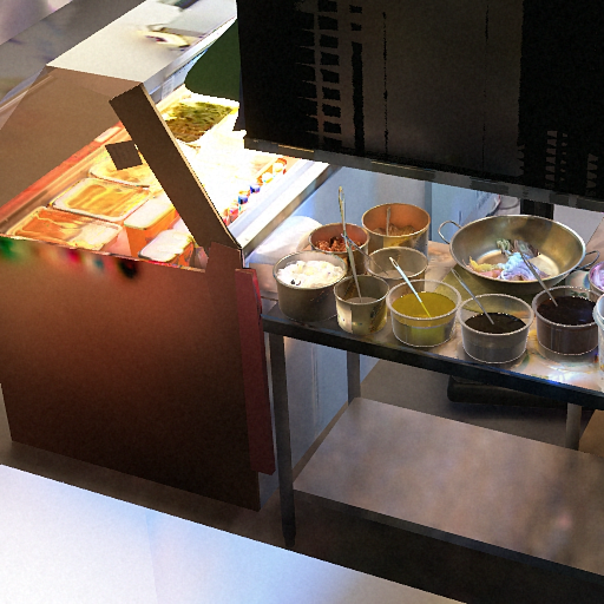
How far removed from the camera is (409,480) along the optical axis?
3889 millimetres

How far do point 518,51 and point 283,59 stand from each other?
1.748ft

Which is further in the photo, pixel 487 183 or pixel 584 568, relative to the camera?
pixel 584 568

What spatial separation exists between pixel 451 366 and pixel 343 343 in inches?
10.99

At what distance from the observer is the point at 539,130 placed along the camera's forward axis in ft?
9.726

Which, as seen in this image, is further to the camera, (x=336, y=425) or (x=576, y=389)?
(x=336, y=425)

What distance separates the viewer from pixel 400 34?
3.033 metres

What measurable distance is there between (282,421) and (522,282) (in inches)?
28.66

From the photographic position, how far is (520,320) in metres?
3.431

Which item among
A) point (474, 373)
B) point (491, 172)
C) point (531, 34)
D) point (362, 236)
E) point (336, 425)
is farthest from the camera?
point (336, 425)

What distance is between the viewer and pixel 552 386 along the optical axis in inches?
129.29

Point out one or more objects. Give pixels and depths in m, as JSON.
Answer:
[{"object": "large round metal pan", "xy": [551, 238], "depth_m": 3.756}, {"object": "small steel pot", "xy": [366, 313], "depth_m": 3.449}]

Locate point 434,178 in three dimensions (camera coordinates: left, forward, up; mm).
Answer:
(-291, 3139, 270)

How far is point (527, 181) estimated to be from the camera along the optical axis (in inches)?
119.60

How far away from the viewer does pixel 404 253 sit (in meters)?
3.648

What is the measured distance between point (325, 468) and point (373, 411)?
294 mm

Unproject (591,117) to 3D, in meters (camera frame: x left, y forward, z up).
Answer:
(-0.586, 2.898, 0.373)

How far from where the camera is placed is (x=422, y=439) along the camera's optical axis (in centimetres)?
403.8
